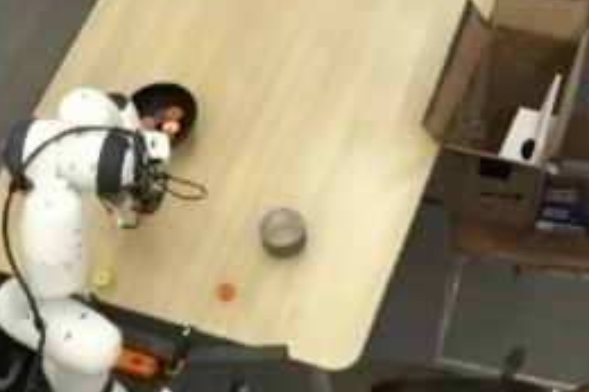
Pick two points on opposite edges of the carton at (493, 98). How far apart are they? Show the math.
Physical size ~ 28.6 cm
Edge pixels: (437, 80), (568, 123)
Size in pixels = sqrt((568 - 437)**2 + (123 - 80)**2) = 138 px
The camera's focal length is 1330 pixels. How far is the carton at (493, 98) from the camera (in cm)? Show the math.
Distance = focal length * physical size / size in pixels = 1330 * 28.6 / 138 = 275.6 cm
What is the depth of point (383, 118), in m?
2.906
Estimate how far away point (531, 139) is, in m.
2.833
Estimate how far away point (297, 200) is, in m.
2.829
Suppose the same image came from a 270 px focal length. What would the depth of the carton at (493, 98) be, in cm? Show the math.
Distance = focal length * physical size / size in pixels = 270 * 28.6 / 138 = 56.0 cm
